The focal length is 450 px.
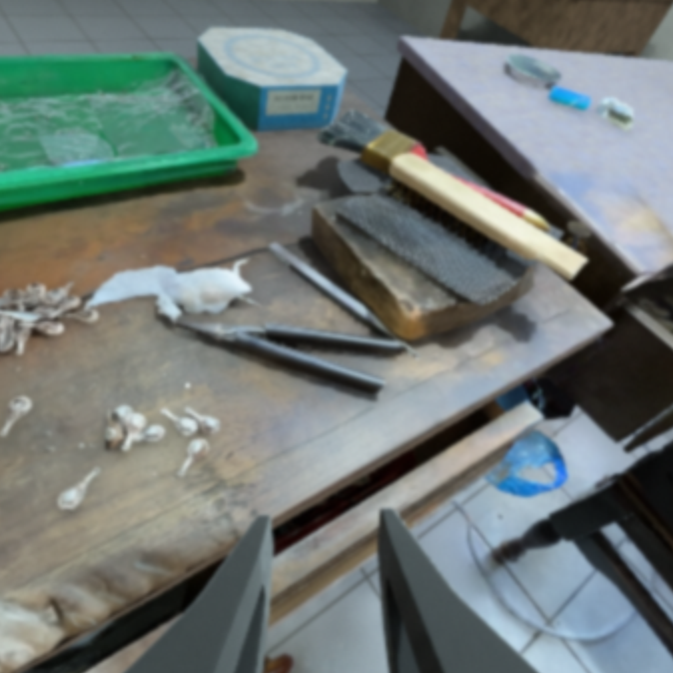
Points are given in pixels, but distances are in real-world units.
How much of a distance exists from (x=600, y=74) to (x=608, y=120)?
20.5 centimetres

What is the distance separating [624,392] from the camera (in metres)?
0.516

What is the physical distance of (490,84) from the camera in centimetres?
65.6

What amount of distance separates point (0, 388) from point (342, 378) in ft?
0.621

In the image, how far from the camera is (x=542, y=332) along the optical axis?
35.9 centimetres

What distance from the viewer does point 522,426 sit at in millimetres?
351

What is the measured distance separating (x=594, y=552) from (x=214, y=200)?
87.5 cm

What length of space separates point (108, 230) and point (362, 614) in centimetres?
90.7

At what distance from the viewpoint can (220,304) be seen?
0.977 feet

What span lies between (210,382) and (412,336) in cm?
14.1

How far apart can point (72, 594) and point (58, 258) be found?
214mm

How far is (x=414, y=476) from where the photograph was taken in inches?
11.87

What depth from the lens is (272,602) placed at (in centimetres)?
24.0

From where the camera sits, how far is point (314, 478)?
0.785 feet

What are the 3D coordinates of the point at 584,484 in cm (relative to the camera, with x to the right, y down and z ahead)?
(68.0, 42.5, 123.2)

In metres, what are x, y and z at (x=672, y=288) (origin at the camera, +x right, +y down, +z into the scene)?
(0.503, -0.063, 0.694)

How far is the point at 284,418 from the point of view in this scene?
0.850ft

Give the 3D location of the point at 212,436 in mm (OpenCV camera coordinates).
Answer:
(-70, 58, 242)
